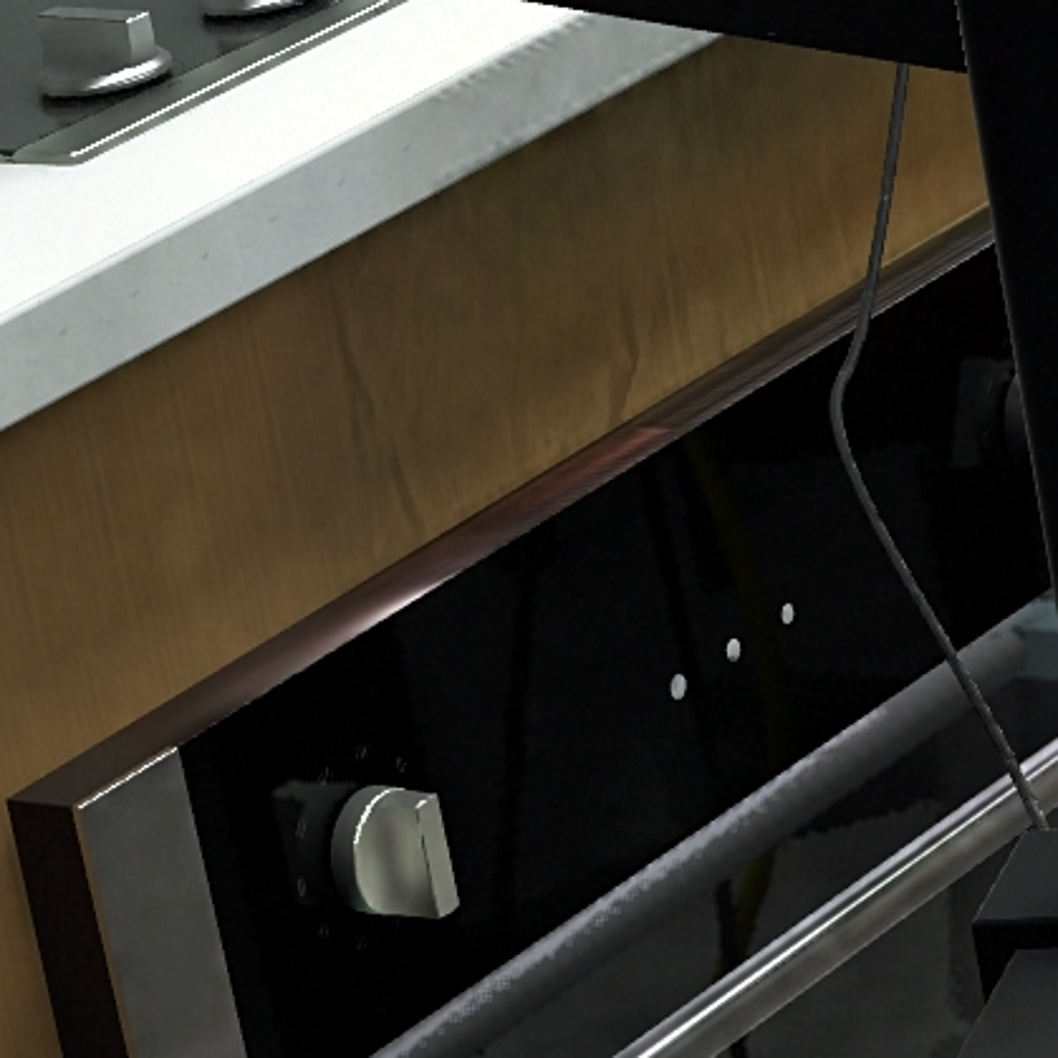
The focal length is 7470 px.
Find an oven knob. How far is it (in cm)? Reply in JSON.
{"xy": [400, 852], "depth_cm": 218.2}
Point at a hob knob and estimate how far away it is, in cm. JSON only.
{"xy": [74, 56], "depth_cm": 225.6}
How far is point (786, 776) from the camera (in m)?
2.369
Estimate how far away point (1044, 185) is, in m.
1.816
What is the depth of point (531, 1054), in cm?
227.0
